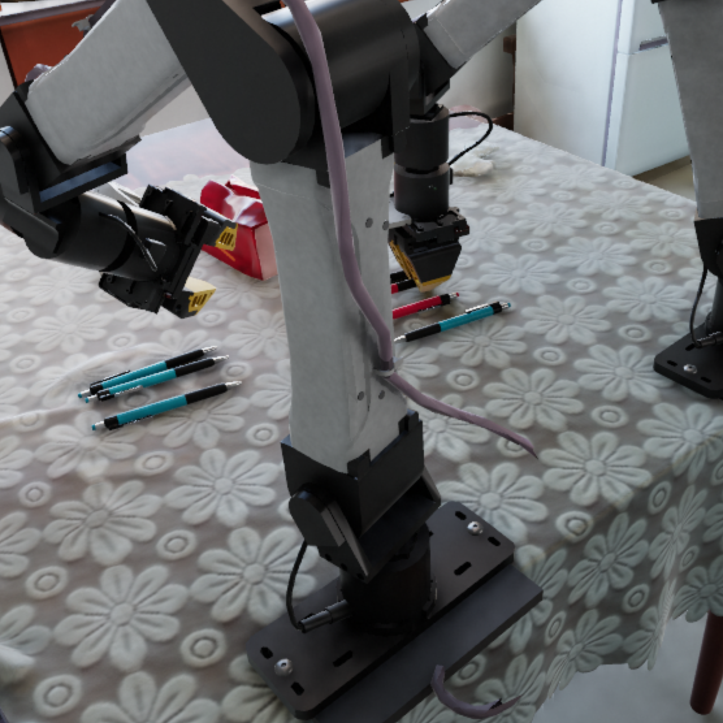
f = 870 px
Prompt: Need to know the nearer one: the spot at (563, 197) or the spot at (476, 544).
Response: the spot at (476, 544)

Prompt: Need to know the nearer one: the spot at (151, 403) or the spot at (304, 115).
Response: the spot at (304, 115)

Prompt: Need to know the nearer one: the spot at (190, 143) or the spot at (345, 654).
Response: the spot at (345, 654)

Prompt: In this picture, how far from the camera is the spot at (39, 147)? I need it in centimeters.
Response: 54.7 cm

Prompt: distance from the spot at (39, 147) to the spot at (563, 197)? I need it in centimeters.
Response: 74.9 cm

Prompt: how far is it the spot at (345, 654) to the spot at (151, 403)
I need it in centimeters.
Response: 33.2 cm

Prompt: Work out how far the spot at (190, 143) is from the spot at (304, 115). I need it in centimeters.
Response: 103.7 cm

